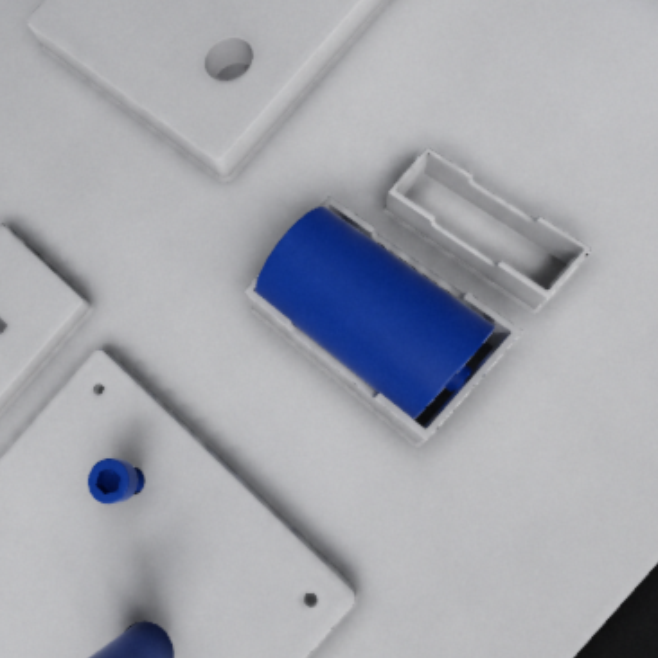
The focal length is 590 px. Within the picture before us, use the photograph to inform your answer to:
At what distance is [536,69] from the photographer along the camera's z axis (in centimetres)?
21.1

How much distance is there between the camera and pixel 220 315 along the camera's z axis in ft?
0.636

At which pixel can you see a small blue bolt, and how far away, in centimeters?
(126, 480), 15.5 centimeters

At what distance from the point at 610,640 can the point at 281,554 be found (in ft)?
0.293

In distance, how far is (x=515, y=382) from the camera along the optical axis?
0.616ft

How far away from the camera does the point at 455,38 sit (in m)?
0.215

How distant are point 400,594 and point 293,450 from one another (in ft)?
0.162

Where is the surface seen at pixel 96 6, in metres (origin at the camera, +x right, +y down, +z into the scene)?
(-0.089, -0.122, 0.208)

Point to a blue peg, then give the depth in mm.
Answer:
[126, 657], 137 mm

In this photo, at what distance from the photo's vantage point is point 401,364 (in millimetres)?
158

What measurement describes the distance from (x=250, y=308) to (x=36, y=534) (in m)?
0.101

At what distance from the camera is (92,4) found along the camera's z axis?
209 mm

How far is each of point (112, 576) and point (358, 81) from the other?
0.183 metres

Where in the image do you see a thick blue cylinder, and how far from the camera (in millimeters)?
(315, 268), 162 millimeters

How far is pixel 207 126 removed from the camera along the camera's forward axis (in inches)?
7.68

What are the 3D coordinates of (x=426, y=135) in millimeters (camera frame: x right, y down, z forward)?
(28, -63, 207)

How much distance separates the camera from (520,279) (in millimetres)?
182

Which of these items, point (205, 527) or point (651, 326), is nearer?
point (205, 527)
